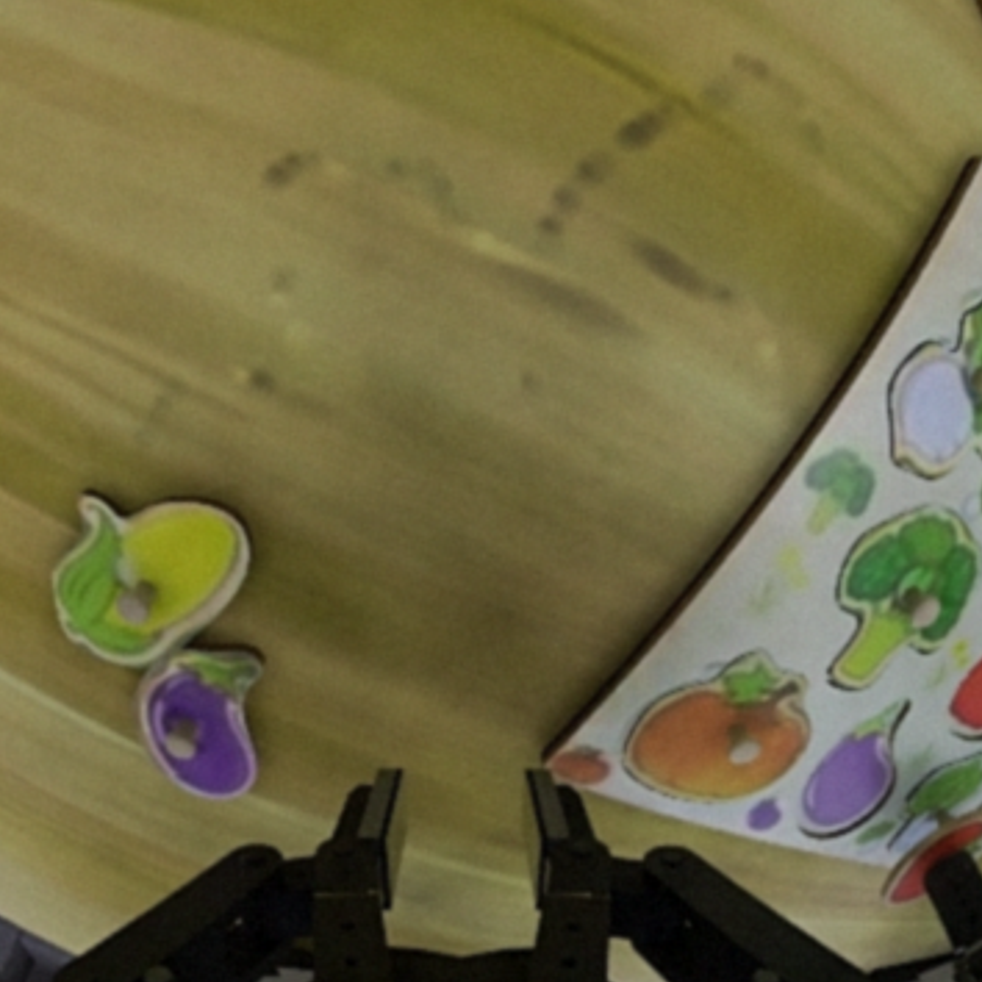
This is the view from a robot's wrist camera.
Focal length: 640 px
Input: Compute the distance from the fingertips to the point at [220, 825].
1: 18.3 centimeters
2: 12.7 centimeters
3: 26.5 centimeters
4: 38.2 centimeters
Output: 2
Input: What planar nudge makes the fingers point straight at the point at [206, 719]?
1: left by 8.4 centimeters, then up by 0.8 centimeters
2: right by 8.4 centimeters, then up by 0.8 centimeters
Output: 1
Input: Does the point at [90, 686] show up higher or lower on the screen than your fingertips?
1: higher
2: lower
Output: 1
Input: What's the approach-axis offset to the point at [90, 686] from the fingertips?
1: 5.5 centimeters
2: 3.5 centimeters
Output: 2
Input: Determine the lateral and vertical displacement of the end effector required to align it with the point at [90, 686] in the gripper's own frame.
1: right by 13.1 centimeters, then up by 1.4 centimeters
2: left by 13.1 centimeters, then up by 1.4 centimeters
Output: 2
